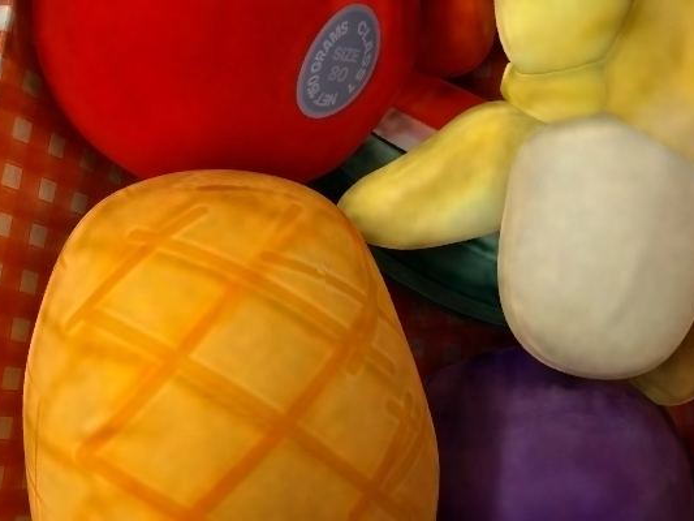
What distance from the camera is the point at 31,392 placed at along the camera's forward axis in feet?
0.470

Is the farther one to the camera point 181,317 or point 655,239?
point 655,239

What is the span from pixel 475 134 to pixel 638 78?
0.045m

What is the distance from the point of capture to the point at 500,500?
6.79 inches

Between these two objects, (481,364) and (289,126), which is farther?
(481,364)

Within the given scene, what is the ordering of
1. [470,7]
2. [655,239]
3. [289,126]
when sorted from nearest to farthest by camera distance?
[655,239] < [289,126] < [470,7]

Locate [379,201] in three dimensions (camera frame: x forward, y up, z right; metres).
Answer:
(0.185, 0.013, 0.007)

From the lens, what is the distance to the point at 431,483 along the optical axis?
154mm

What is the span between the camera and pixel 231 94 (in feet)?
0.542

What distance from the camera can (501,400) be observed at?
0.193 metres

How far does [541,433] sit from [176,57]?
0.106 metres

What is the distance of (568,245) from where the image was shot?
0.158 metres

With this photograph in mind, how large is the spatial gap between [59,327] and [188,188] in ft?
0.113

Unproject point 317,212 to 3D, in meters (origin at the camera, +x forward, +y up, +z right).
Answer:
(0.160, 0.009, -0.006)

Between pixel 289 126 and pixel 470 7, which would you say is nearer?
pixel 289 126

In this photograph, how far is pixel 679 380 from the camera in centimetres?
19.3

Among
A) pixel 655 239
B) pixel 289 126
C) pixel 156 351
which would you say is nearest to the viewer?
pixel 156 351

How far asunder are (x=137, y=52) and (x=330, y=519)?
0.303ft

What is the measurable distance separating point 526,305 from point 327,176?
73 millimetres

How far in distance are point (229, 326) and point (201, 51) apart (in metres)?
0.057

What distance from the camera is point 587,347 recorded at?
16.0cm

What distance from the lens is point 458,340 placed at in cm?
24.2

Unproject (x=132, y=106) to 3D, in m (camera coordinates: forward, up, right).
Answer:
(0.167, 0.030, -0.042)
